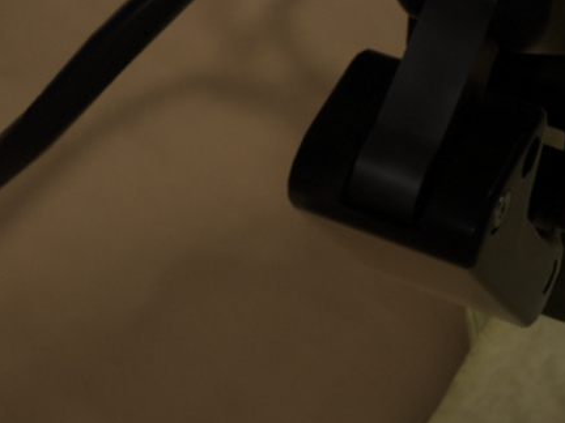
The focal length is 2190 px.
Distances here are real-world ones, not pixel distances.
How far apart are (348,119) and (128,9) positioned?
0.217ft

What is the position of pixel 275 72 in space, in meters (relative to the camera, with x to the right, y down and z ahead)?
(-0.002, -0.031, 0.491)

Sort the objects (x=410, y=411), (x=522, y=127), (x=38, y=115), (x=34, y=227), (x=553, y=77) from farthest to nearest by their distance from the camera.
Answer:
(x=34, y=227)
(x=410, y=411)
(x=553, y=77)
(x=522, y=127)
(x=38, y=115)

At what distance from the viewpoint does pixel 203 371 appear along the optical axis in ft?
1.493

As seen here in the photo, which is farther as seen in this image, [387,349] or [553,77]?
[387,349]

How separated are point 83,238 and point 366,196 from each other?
0.203m

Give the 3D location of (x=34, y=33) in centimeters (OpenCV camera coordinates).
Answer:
(-5.7, -4.1, 50.4)

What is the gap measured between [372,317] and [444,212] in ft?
0.608

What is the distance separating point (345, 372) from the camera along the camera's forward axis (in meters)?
0.451

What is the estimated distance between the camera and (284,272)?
0.465 meters

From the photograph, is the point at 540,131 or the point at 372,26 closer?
the point at 540,131

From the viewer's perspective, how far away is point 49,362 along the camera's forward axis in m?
0.460

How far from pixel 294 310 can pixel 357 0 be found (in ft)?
0.264

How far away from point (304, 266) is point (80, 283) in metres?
0.048

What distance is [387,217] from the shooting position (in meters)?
0.280

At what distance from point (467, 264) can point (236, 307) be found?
19.0cm

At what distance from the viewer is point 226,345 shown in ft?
1.501

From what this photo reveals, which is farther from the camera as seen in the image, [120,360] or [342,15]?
[342,15]

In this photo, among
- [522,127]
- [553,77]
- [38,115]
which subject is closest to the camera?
[38,115]

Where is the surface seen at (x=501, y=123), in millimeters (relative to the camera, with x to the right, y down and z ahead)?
(28, -11, 279)

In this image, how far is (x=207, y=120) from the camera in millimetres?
487

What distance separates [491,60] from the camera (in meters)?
0.286

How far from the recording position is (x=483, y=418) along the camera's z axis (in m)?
0.414
